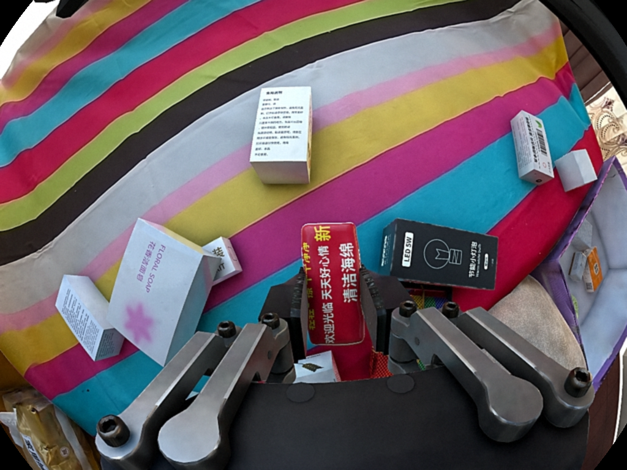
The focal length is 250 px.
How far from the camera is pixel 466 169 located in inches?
7.78

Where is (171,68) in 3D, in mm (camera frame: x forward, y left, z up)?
(235, 181, 212)

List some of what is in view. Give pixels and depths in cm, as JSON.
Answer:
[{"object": "red wrapped block", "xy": [339, 308], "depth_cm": 11.1}, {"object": "plain white box", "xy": [567, 167], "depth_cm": 17.5}, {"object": "black box", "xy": [412, 263], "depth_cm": 15.0}, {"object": "large white box", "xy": [150, 292], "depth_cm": 14.4}, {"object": "long white box", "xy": [105, 338], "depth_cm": 15.6}]

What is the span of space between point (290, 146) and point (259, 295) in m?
0.113

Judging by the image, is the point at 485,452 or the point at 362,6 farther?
the point at 362,6

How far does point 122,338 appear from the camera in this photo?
0.183m

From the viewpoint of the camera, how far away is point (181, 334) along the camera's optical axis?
15.0 centimetres

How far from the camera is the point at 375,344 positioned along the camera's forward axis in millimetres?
80

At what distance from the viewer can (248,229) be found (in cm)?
19.8

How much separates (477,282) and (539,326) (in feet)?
0.321

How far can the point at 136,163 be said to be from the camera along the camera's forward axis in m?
0.216

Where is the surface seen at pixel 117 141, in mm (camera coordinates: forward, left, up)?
(219, 229, 110)

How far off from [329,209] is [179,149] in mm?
161

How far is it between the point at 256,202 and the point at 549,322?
0.286 meters

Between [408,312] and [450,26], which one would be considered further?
[450,26]

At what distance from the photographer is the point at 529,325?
151 millimetres

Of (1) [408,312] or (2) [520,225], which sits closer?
(1) [408,312]

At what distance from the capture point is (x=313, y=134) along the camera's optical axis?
0.688 ft
